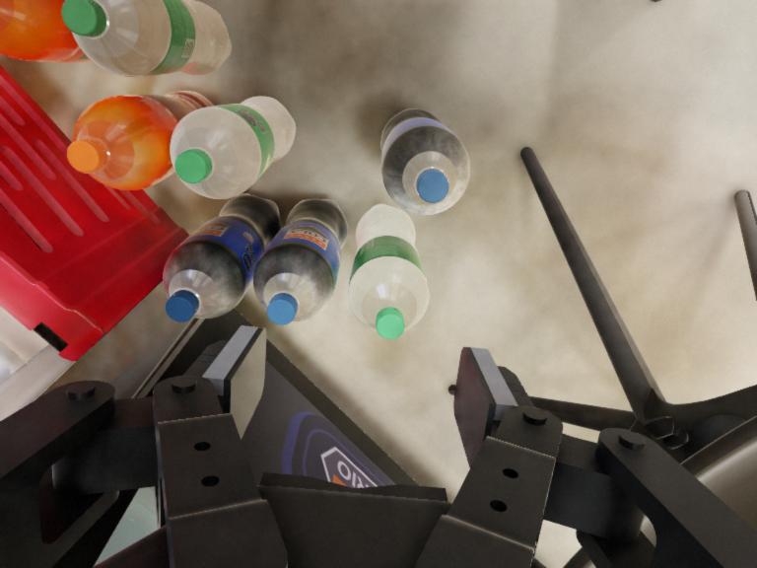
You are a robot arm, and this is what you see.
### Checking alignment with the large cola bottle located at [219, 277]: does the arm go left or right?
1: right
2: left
2: left

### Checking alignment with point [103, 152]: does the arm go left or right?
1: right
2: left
2: left

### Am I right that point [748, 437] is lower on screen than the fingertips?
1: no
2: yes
2: yes

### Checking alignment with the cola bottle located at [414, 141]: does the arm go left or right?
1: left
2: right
2: right

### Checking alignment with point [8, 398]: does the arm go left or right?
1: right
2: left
2: left

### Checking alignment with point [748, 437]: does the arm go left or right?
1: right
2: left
1: right

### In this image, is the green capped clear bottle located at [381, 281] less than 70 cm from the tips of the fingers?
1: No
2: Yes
2: Yes

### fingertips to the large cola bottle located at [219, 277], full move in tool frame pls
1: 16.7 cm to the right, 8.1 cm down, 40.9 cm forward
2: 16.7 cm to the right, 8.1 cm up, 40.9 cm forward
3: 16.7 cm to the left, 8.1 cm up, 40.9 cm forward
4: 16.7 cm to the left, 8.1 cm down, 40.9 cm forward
4: 16.7 cm to the left, 8.1 cm down, 40.9 cm forward

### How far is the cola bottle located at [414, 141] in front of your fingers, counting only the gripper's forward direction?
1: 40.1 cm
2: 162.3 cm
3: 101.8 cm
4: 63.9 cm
1: 40.1 cm

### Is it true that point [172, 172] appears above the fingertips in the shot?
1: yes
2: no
1: yes

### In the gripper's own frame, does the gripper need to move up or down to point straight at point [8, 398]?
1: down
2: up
1: down

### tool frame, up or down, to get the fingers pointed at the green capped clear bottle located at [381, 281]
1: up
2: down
2: down

